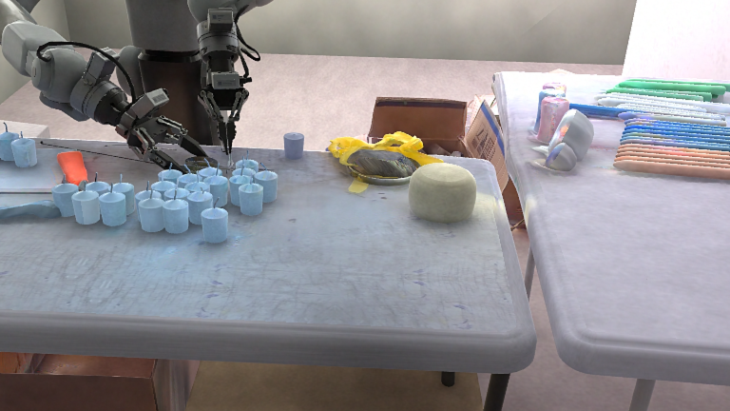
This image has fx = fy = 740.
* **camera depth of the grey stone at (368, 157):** 1.30 metres
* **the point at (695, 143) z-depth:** 1.45 metres
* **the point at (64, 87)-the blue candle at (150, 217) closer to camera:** the blue candle at (150, 217)
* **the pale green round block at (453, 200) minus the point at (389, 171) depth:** -0.17 metres
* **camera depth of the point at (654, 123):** 1.55 metres
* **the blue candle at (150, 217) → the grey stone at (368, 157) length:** 0.40 metres
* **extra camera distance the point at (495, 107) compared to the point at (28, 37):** 1.39 metres
